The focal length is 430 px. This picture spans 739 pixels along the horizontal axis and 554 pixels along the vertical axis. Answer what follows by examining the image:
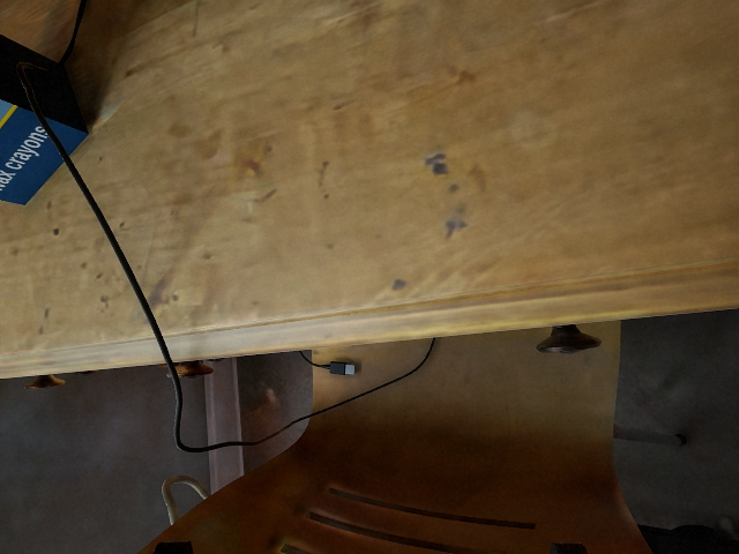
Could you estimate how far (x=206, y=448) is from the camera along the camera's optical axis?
0.928ft

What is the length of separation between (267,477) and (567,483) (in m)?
0.298

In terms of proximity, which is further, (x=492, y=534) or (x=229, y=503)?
(x=229, y=503)

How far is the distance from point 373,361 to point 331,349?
0.059 m

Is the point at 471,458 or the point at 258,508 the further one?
the point at 471,458

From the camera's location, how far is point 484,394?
51.1 centimetres

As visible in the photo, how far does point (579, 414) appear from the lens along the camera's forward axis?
18.56 inches

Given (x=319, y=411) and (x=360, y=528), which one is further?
(x=319, y=411)

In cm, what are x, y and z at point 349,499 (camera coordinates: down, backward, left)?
(21.4, -41.9, 1.9)

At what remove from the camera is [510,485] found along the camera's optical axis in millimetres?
434

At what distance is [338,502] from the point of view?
1.353ft

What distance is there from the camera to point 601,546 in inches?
13.13

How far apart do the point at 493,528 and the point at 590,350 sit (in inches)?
8.59

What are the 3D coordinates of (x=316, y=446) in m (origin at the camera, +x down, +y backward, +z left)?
(0.201, -0.516, 0.062)

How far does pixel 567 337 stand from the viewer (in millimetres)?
222

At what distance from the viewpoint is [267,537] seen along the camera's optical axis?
14.08 inches

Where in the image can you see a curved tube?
(168, 498)

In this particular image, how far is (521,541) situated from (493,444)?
0.445 ft
